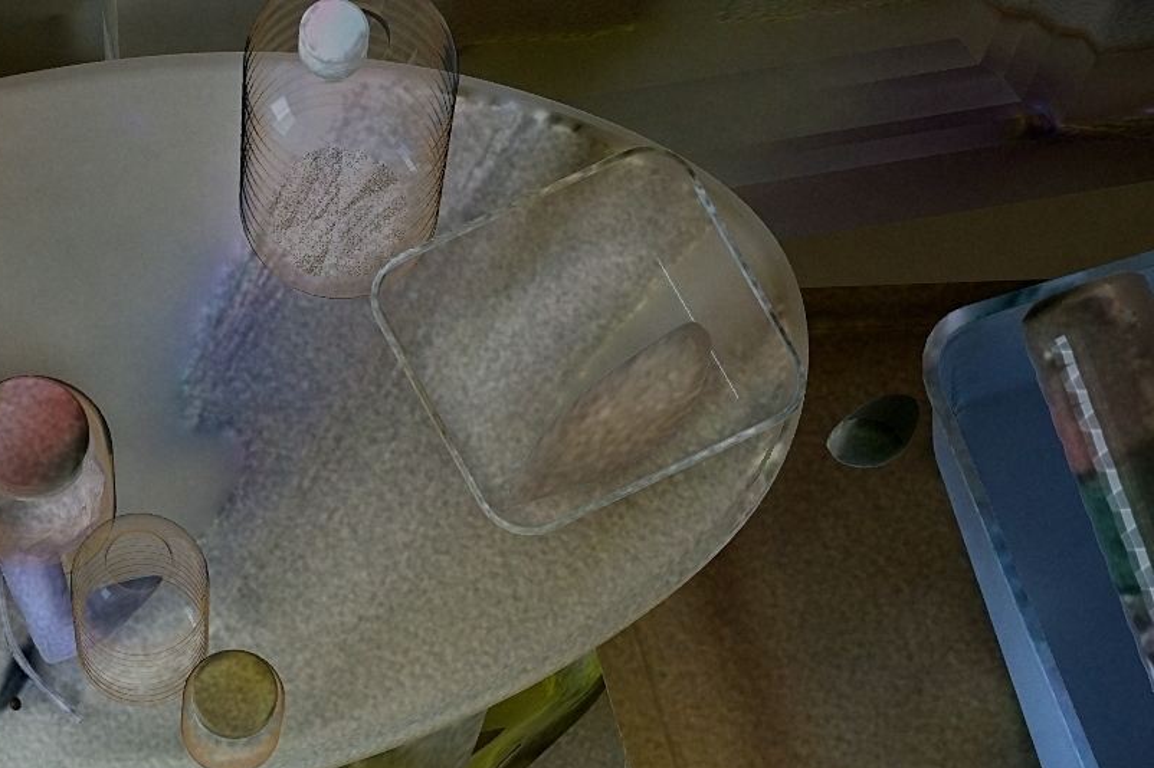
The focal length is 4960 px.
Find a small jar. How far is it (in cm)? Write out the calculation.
Pixel: (243, 695)
Opposite edges: (181, 712), (283, 712)
Apparent size = 283 − 181 = 102 px
Physical size ≈ 4.2 cm
Distance = focal length × physical size ÷ apparent size = 4960 × 4.2 ÷ 102 = 204.2 cm
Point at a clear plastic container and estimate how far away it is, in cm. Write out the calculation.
Pixel: (571, 410)
Opposite edges: (428, 414), (746, 264)
Apparent size = √((746 − 428)² + (414 − 264)²) = 352 px
Physical size ≈ 14.8 cm
Distance = focal length × physical size ÷ apparent size = 4960 × 14.8 ÷ 352 = 208.5 cm
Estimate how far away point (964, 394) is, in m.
2.381
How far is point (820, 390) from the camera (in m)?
2.412
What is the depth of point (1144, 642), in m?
2.174
